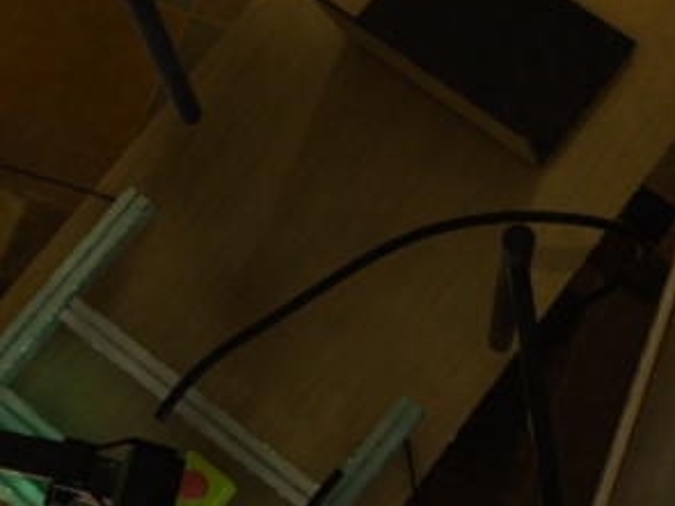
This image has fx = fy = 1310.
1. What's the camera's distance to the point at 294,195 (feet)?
~5.9 feet
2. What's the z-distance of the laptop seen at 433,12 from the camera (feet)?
~6.1 feet
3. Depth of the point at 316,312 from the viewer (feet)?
~5.8 feet
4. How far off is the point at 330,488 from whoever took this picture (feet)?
~5.4 feet
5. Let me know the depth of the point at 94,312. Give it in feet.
~5.7 feet
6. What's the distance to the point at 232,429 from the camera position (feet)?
~5.5 feet
